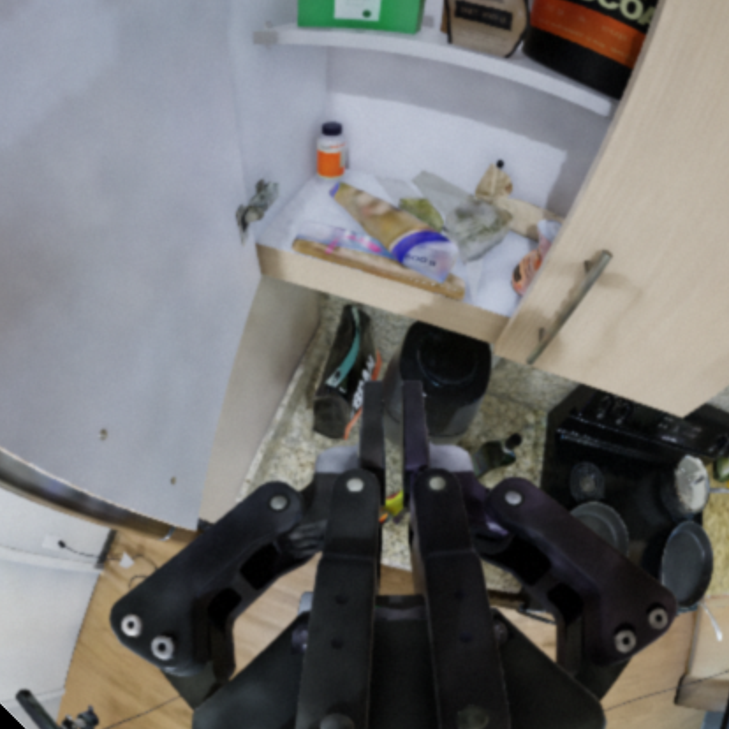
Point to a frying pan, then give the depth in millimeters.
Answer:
(682, 564), 755 millimeters

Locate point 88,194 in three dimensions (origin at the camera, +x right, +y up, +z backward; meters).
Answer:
(-0.172, 0.101, -0.160)

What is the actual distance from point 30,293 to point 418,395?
20.0 centimetres

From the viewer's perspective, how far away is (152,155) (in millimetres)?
214

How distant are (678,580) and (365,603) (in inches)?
55.97

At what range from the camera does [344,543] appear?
0.072m

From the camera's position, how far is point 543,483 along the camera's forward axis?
3.216ft

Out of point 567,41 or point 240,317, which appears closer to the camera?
point 567,41

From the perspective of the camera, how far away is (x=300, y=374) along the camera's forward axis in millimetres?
1033

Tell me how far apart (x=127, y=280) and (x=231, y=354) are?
0.845 ft

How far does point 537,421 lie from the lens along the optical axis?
110.9 centimetres

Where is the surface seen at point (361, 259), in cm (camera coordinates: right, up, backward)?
(-0.4, 14.8, -49.5)

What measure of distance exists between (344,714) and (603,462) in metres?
1.257

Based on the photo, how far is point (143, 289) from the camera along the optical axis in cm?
24.7

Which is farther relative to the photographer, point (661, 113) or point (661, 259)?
point (661, 259)

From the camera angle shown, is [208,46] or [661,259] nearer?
[208,46]

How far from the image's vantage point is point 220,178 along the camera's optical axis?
1.146ft

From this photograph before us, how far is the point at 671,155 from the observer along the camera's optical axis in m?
0.200
